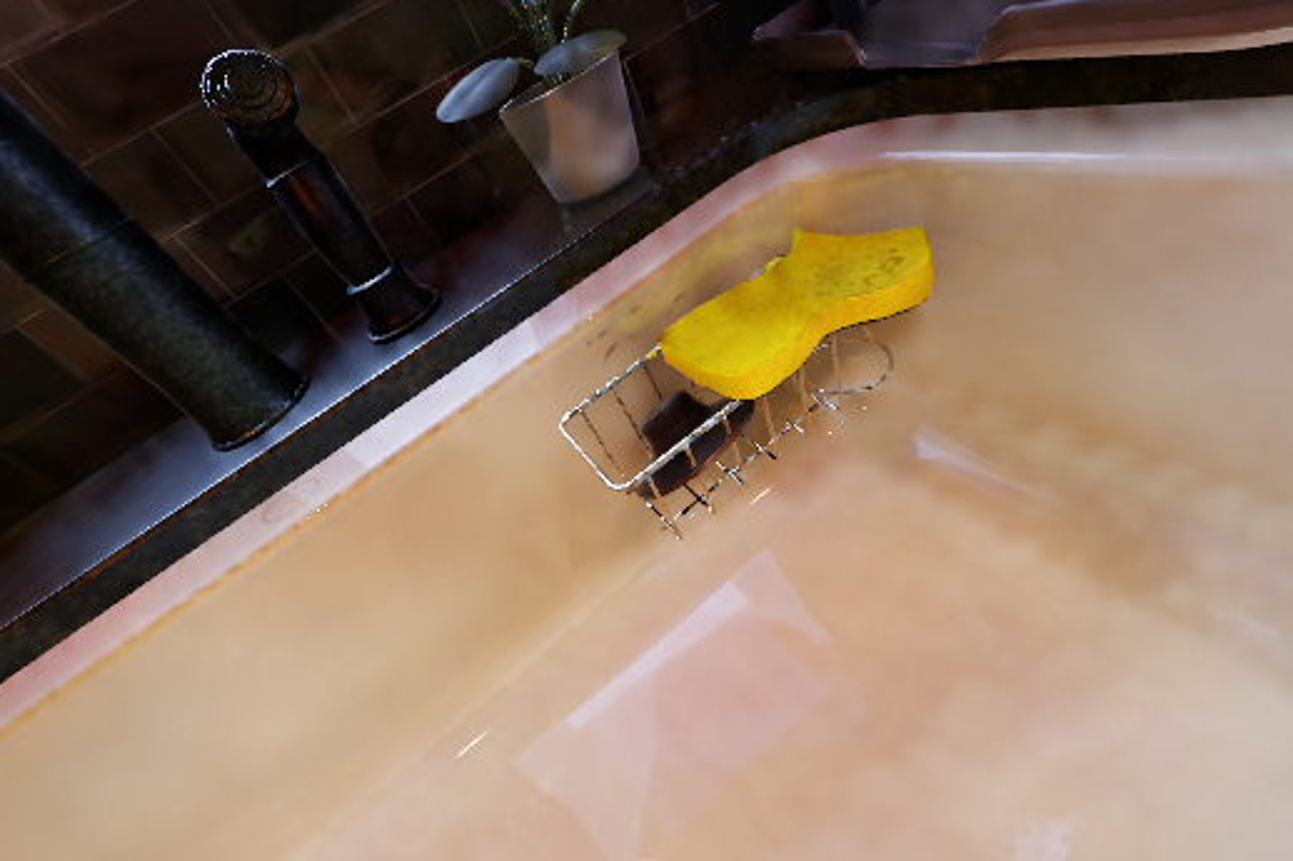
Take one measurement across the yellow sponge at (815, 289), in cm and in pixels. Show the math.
Real size ~ 13.5 cm
Endpoints: (679, 370), (920, 228)
Size in pixels = sqrt((920 - 679)**2 + (370 - 228)**2) = 280 px
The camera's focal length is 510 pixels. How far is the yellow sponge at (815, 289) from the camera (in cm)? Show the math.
Distance from the camera = focal length * real size / size in pixels = 510 * 13.5 / 280 = 24.6 cm
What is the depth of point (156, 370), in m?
0.236
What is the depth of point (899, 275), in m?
0.223
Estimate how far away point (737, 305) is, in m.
0.258
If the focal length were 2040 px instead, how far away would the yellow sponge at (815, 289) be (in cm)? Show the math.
Distance from the camera = focal length * real size / size in pixels = 2040 * 13.5 / 280 = 98.4 cm
